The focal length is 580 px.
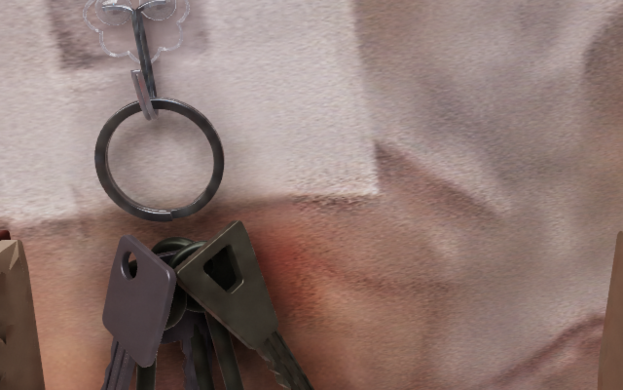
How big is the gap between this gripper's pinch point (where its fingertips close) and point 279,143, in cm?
7.9

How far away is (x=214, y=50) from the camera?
0.451 ft

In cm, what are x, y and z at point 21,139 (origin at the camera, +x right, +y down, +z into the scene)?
(-6.9, -1.3, 13.8)

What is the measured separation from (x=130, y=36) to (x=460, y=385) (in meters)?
0.13

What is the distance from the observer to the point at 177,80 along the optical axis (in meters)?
0.14

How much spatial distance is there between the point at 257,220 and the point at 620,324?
0.10m

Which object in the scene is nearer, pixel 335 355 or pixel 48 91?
pixel 48 91

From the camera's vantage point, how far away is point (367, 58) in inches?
5.59

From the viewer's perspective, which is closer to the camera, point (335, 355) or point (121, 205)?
point (121, 205)

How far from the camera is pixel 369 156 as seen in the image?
14.9 cm

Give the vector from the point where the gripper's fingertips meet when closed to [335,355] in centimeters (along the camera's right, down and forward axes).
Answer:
(0.6, 3.0, 9.3)

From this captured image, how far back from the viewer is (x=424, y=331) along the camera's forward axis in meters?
0.17

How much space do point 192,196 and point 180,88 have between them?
1.07 inches

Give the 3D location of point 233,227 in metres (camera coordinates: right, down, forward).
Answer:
(-0.019, 0.008, 0.141)

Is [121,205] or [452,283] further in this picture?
[452,283]

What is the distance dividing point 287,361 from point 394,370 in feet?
0.12

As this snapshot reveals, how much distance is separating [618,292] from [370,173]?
3.41 inches

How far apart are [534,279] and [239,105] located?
0.10 m

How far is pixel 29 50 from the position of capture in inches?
5.24

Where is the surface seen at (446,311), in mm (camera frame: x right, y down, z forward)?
(38, 33, 165)

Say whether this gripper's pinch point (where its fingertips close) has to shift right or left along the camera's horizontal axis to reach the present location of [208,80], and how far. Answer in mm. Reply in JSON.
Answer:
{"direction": "left", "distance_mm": 26}

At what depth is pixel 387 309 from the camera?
6.40 inches

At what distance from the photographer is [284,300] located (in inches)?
6.22

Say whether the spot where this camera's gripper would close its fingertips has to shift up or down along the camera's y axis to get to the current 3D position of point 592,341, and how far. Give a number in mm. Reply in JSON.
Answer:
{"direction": "down", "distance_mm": 29}

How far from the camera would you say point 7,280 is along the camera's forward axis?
65mm
